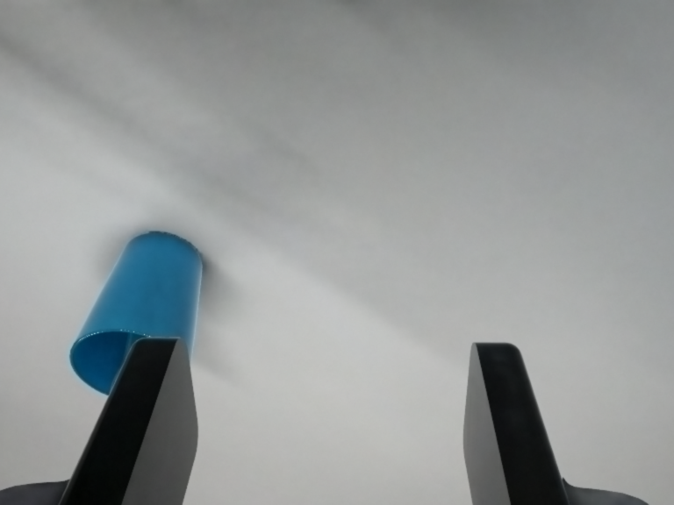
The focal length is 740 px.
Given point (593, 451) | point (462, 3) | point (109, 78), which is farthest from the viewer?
point (593, 451)

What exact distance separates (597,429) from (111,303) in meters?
0.24

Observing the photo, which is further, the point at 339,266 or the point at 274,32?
the point at 339,266

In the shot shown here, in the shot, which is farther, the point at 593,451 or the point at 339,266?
the point at 593,451

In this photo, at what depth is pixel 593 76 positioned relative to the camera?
0.23 meters

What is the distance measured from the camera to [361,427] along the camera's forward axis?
0.38 meters

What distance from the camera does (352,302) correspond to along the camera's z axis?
0.31 meters

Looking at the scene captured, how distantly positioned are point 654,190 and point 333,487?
0.25 m

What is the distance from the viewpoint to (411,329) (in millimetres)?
322

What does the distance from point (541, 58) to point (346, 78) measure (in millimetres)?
62

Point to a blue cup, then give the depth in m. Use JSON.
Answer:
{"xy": [144, 268], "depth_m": 0.271}

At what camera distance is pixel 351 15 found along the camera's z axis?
224 mm

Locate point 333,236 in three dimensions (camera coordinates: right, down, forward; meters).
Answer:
(-0.001, -0.006, 0.287)

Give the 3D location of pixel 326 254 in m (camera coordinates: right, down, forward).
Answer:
(-0.004, 0.001, 0.294)

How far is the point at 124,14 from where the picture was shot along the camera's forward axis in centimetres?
22.8

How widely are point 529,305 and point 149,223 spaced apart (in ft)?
0.52

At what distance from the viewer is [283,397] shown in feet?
1.19

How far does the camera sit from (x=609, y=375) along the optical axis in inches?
13.32
